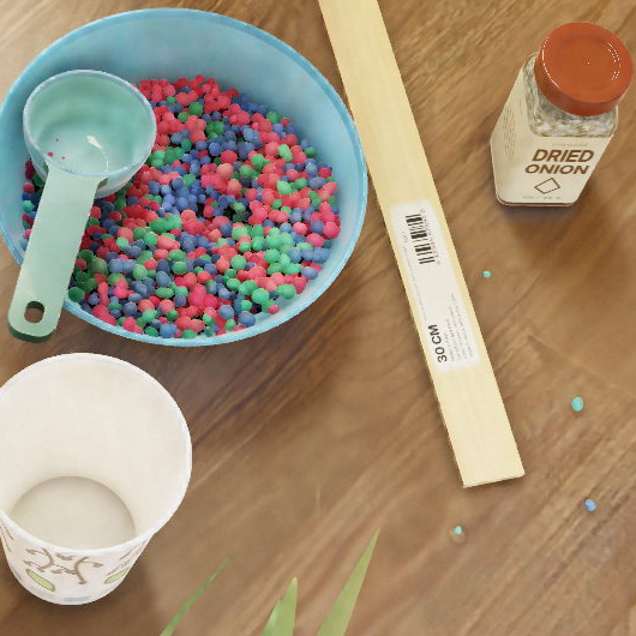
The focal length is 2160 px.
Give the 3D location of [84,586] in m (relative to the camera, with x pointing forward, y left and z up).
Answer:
(0.923, 0.100, -0.115)

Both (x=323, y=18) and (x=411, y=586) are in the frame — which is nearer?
(x=411, y=586)

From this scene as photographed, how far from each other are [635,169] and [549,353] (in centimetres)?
11.7

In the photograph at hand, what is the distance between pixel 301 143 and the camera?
1030 mm

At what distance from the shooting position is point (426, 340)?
1040 mm

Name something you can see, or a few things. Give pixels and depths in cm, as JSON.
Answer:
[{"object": "white patterned paper cup", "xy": [73, 439], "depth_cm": 95.1}, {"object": "light wooden ruler", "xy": [442, 334], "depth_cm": 104.3}, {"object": "blue bowl", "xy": [256, 75], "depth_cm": 103.7}, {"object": "teal measuring scoop", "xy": [108, 124], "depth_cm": 102.5}]

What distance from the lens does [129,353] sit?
1.018m

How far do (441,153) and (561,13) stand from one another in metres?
0.111

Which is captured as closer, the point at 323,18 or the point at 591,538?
the point at 591,538

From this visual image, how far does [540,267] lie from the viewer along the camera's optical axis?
3.515ft

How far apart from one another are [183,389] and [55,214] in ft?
0.359

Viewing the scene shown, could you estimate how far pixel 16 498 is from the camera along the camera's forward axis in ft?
3.175

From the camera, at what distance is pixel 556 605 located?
998 mm

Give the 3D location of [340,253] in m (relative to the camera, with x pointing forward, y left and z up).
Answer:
(0.987, -0.010, 0.029)

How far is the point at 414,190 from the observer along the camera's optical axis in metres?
1.074

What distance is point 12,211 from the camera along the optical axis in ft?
3.233

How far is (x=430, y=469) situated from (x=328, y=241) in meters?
0.118

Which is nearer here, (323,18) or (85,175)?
(85,175)
